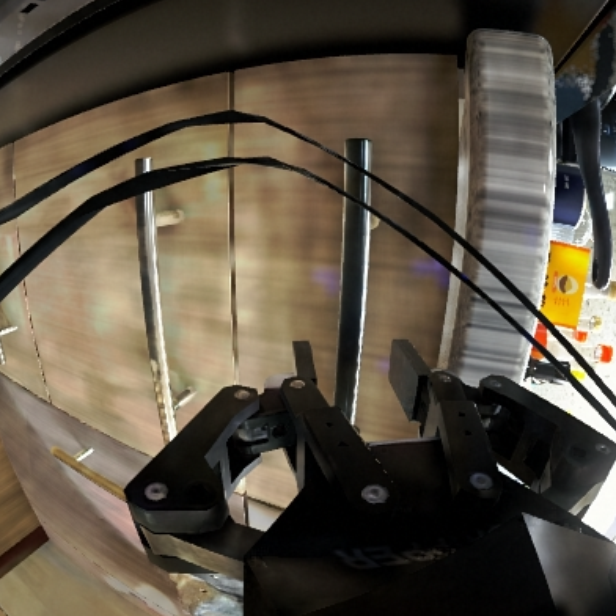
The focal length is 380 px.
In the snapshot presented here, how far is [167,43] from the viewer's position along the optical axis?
156 mm

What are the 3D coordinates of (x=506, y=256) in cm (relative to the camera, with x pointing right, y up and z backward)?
(8.1, 2.1, -13.8)

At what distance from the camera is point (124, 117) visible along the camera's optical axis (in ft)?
0.737

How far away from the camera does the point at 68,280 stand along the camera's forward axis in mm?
295

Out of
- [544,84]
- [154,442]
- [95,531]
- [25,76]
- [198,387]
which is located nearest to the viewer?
[544,84]

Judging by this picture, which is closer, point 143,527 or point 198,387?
point 143,527

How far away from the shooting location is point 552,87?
11.2 centimetres

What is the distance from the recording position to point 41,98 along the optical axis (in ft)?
0.662

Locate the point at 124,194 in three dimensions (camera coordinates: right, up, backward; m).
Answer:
(-0.043, 0.027, -0.079)

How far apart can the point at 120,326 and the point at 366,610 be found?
0.955ft

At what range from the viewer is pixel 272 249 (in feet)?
0.698

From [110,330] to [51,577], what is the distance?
734mm

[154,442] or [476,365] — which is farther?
[154,442]

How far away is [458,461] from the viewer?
0.080 metres

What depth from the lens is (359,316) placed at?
16.8 cm

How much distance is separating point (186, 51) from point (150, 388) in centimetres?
25.1

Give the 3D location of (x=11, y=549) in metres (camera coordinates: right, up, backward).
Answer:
(-0.726, -0.604, -0.593)

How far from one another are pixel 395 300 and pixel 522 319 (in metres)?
0.070

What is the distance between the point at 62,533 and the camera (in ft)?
1.833

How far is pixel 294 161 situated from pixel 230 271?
0.078 meters

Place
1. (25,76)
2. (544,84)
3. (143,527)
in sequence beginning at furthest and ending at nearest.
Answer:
(25,76), (544,84), (143,527)

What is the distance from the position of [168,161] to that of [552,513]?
25.8cm

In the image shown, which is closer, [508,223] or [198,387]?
[508,223]
